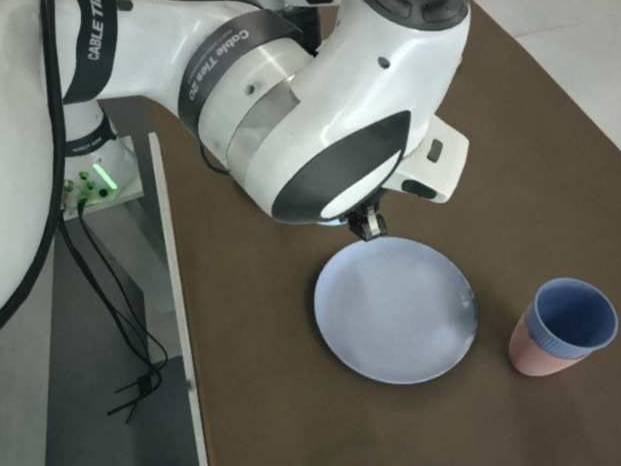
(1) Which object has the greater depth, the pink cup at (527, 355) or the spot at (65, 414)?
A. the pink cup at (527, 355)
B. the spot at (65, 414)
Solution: B.
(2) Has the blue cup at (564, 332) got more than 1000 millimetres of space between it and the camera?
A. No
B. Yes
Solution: A.
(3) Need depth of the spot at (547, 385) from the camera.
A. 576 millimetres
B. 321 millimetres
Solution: A.
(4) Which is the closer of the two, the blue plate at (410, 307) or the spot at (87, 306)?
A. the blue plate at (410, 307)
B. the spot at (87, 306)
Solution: A.
